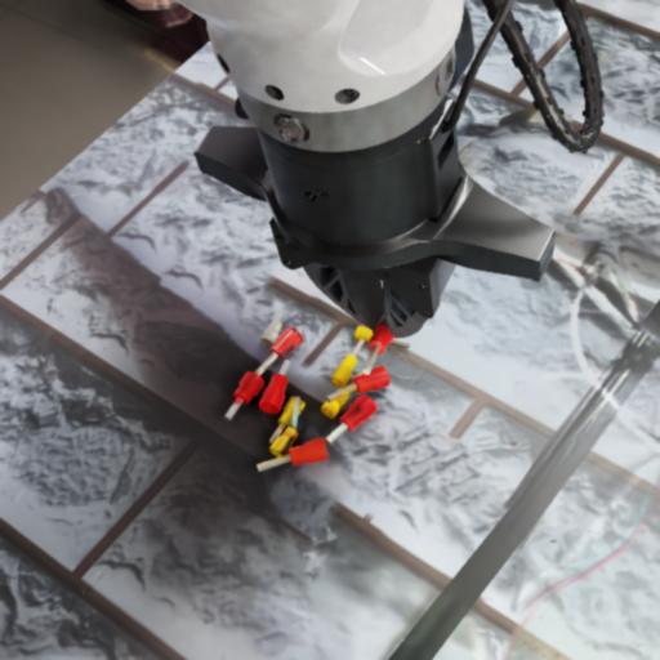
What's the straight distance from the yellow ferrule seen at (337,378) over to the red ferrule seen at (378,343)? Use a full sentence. The red ferrule seen at (378,343) lies at a distance from the yellow ferrule seen at (337,378) of about 1.6 in.
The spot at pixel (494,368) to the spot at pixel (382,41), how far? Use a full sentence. In the real scene, the spot at pixel (494,368) and the spot at pixel (382,41) are separated by 9.6 in, point to point.
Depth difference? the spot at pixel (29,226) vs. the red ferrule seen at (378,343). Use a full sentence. From the camera, the spot at pixel (29,226) is more distant than the red ferrule seen at (378,343) by 4.7 in.
